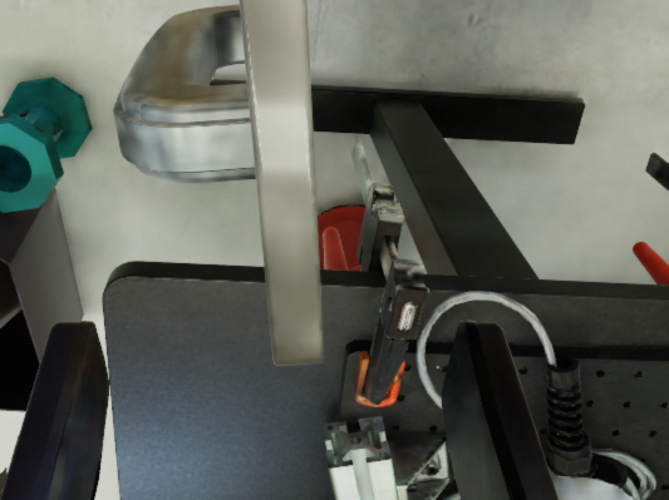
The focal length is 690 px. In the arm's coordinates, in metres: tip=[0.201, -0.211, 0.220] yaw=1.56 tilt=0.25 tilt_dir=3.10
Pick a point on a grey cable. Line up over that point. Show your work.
Grey cable: pixel (539, 331)
Spot straight below the gripper: (267, 93)
Gap right in the image ≈ 0.161 m
Gap up in the image ≈ -0.165 m
Image right, in the arm's axes = (cos(yaw), sin(yaw)) = (cos(1.56), sin(1.56)) = (0.011, 1.000)
Image up, in the arm's axes = (-sin(yaw), cos(yaw)) = (-1.000, 0.011)
Move = gap right · image right + gap up · image up = 0.161 · (0.011, 1.000) + (-0.165) · (-1.000, 0.011) = (0.167, 0.159) m
Goal = tip + move = (0.201, -0.211) + (0.167, 0.159) = (0.368, -0.052) m
Length of the move = √(0.167² + 0.159²) = 0.231 m
Lined up already (within 0.02 m)? 0.231 ≥ 0.02, so no
